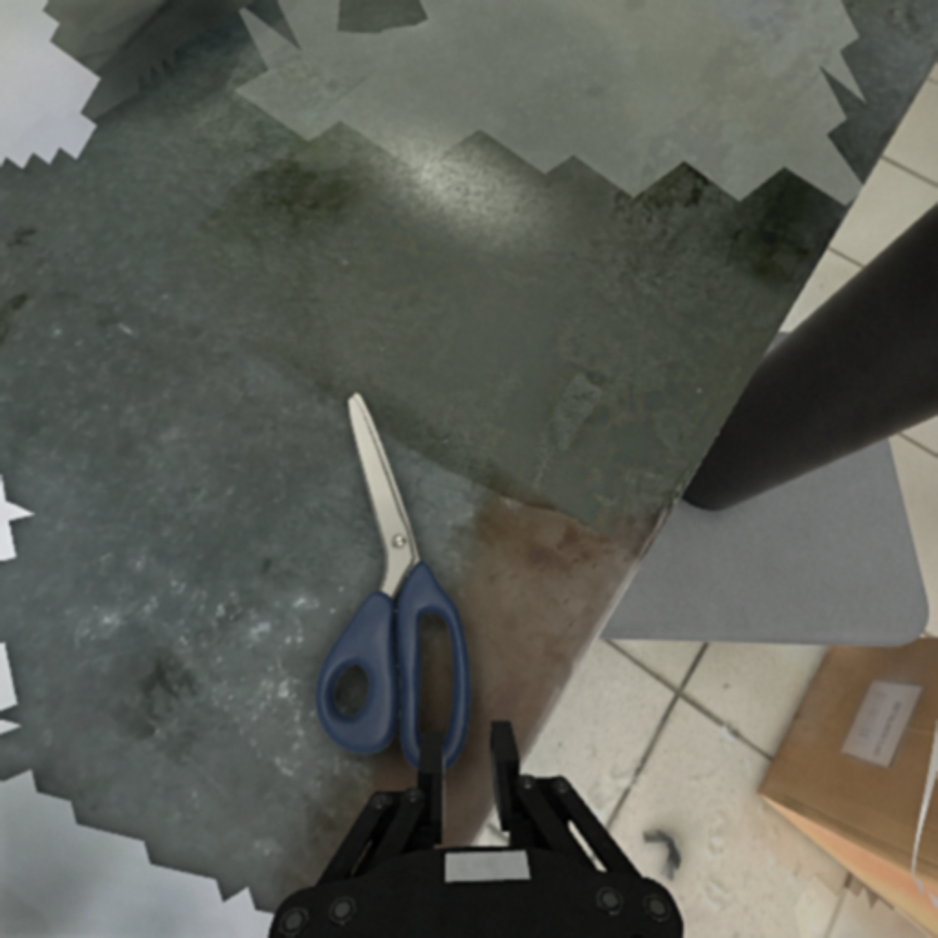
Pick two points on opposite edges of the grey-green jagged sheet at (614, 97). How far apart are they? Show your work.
True size ~ 40.2 cm
Endpoints: (234, 89), (837, 102)
Size in pixels = sqrt((837 - 234)**2 + (102 - 89)**2) = 603 px
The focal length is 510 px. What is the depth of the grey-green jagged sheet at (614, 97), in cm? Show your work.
Distance = focal length * true size / size in pixels = 510 * 40.2 / 603 = 34.0 cm
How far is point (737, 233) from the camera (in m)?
0.31
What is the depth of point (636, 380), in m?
0.28
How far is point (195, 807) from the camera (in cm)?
21.1
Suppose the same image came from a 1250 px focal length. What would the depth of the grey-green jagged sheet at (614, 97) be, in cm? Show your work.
Distance = focal length * true size / size in pixels = 1250 * 40.2 / 603 = 83.3 cm
